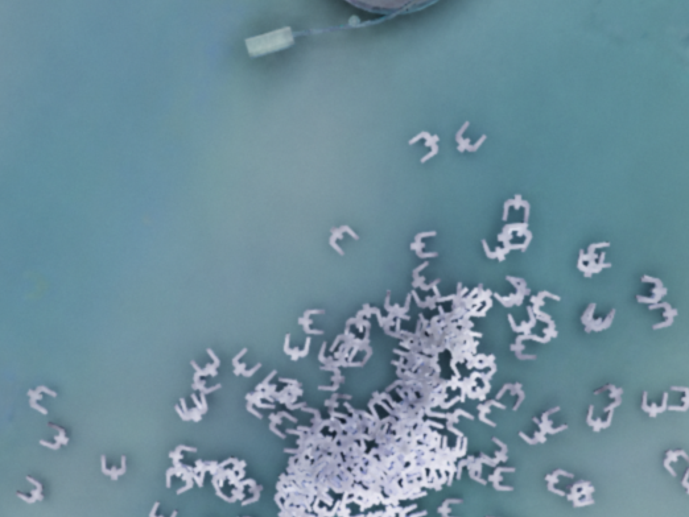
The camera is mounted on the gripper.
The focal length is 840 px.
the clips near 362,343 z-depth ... 22.3 centimetres.
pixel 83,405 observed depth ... 23.0 centimetres.
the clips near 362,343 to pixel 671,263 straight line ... 8.5 centimetres.
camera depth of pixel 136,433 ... 23.1 centimetres.
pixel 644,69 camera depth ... 21.8 centimetres.
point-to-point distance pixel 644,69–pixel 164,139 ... 12.5 centimetres.
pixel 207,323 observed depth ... 22.7 centimetres.
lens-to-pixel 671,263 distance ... 22.4 centimetres.
